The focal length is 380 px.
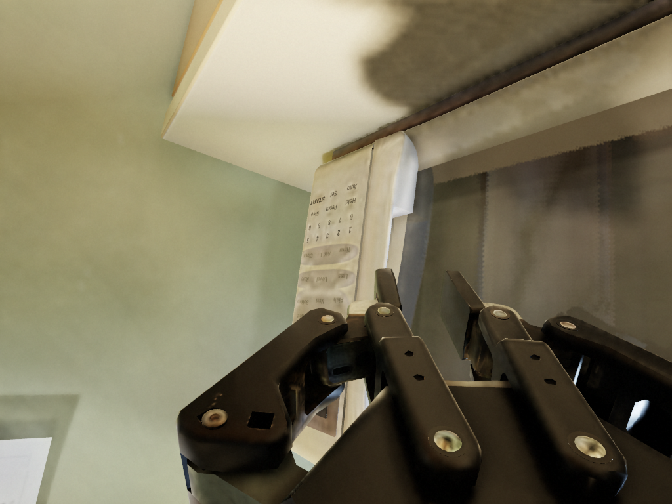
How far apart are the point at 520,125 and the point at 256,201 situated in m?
0.346

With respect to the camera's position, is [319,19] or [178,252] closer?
[319,19]

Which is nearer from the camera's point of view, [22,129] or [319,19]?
[319,19]

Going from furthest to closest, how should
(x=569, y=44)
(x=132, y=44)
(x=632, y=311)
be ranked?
1. (x=132, y=44)
2. (x=569, y=44)
3. (x=632, y=311)

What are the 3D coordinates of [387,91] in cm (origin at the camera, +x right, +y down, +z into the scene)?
(4.1, -12.8, 30.1)

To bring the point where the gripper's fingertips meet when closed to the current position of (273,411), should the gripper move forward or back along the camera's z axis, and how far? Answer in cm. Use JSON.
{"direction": "back", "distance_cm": 8.8}

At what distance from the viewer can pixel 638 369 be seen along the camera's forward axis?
0.319ft

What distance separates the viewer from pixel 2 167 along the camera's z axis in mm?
352

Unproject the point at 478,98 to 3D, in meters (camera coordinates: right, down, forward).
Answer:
(0.102, -0.110, 0.269)

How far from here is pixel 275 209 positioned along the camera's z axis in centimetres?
51.2

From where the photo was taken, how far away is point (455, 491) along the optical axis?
0.064 meters

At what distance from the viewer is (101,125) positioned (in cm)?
40.2

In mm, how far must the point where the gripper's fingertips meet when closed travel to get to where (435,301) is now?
85

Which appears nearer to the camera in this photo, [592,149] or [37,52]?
[592,149]

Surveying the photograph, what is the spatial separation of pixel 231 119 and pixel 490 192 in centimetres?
26.2

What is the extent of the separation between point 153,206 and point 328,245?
0.218 metres

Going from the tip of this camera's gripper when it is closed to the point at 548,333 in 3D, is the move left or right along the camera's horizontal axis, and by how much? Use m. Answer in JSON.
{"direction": "right", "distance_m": 0.031}

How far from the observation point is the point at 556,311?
0.187 m

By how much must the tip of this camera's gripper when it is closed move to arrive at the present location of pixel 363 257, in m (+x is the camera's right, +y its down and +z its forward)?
(-0.013, -0.012, 0.126)

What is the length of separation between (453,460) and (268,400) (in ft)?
0.131

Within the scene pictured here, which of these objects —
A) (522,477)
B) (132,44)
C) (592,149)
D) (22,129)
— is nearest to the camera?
(522,477)

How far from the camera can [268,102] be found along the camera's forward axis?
0.337 metres

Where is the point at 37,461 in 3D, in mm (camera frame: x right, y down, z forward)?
(-259, 182, 327)

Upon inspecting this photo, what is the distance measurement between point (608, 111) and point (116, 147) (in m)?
0.435

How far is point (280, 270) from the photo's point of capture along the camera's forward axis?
19.98 inches

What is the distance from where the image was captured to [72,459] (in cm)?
36.0

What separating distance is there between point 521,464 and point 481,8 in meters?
0.236
